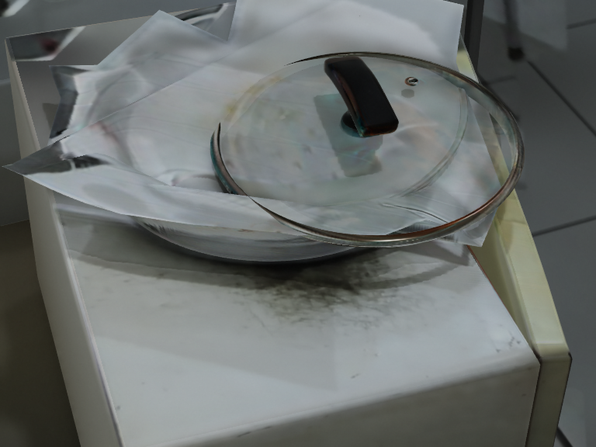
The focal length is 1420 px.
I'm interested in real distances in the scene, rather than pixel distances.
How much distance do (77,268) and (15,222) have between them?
21.25 inches

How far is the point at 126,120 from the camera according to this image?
1.09 metres

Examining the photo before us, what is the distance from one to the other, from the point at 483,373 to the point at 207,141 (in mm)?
277

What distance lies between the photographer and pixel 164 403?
3.147ft

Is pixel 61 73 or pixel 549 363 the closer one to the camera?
pixel 549 363

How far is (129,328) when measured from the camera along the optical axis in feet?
3.32

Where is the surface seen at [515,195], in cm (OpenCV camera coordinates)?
(17.4, -2.3, 113.3)

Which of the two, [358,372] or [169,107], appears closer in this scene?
[358,372]

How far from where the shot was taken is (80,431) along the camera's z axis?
1282mm

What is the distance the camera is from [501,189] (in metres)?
1.04

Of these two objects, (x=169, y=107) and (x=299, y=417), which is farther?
(x=169, y=107)

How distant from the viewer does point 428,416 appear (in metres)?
0.99

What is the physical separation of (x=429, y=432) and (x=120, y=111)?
13.54 inches

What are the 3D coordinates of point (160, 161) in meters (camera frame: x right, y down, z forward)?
(-0.104, -0.047, 1.066)

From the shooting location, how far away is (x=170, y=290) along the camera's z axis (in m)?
1.04

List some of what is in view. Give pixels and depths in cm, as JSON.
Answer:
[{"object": "glass pot lid", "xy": [297, 143], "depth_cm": 106.2}, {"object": "white paper sheets", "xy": [94, 150], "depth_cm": 106.6}]

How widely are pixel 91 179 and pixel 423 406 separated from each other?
0.953 feet

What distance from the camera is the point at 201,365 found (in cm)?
98.6
